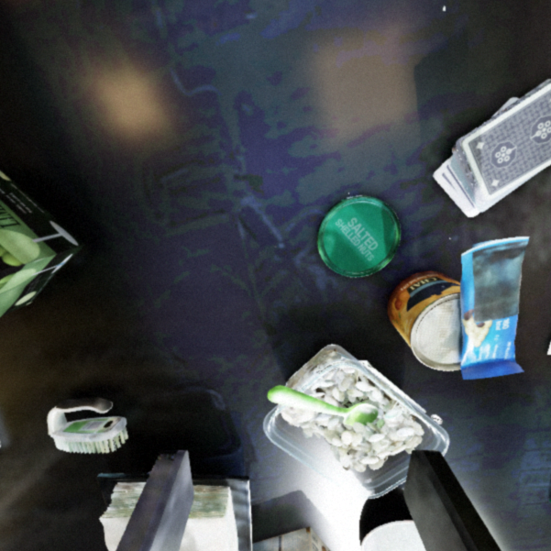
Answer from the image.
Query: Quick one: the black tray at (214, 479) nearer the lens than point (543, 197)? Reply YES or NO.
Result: NO.
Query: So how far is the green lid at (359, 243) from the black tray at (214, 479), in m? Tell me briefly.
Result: My estimate is 0.373 m.
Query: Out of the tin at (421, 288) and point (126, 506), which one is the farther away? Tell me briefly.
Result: It's point (126, 506).
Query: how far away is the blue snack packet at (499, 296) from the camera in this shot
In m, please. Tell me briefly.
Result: The blue snack packet at (499, 296) sits about 0.207 m away.
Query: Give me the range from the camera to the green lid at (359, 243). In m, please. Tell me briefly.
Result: 0.271 m or so.
